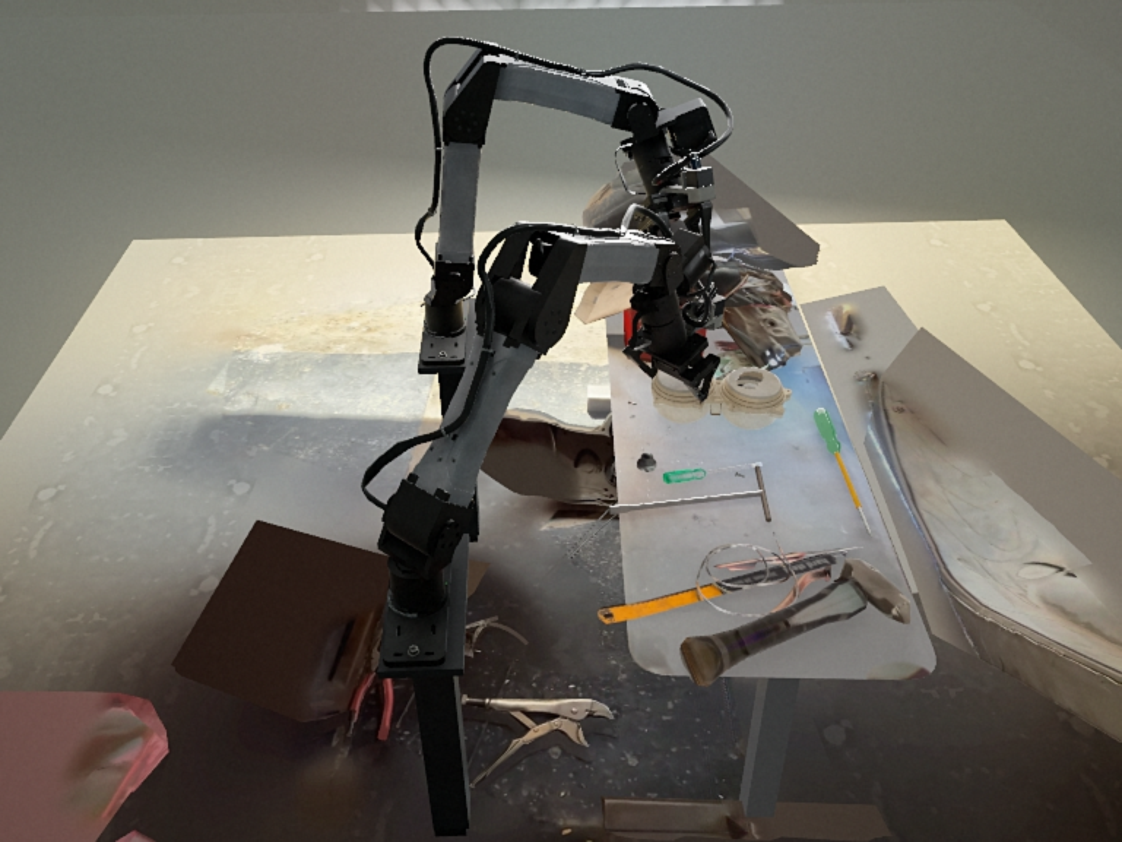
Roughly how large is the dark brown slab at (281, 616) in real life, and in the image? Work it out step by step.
Actual size ≈ 27.5 cm
Edge pixels: (213, 593), (369, 647)
Size in pixels = √((369 - 213)² + (647 - 593)²) = 165 px
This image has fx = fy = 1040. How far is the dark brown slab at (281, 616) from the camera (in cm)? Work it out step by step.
Depth = focal length × actual size / size in pixels = 1040 × 27.5 / 165 = 173.3 cm
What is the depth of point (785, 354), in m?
1.671
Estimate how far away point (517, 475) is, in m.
2.049
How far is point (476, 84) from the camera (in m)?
1.458
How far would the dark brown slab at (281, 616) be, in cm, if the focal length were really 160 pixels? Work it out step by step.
Depth = focal length × actual size / size in pixels = 160 × 27.5 / 165 = 26.7 cm
